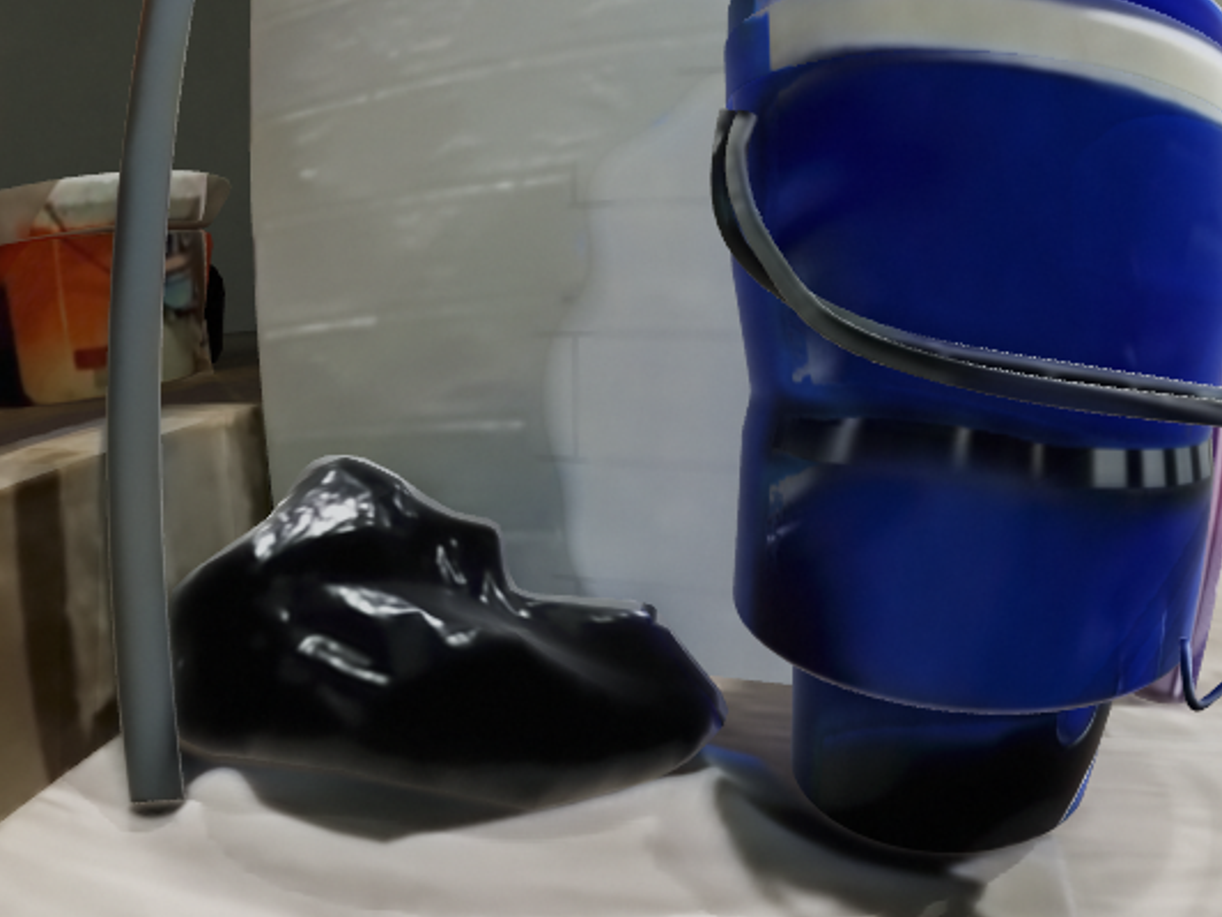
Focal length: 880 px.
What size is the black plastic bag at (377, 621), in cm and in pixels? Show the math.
Actual size ≈ 27.6 cm
Edge pixels: (174, 586), (711, 679)
Apparent size = √((711 - 174)² + (679 - 586)²) = 545 px
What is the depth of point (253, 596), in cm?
39.7
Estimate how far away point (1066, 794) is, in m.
0.359
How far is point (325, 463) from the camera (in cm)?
45.9
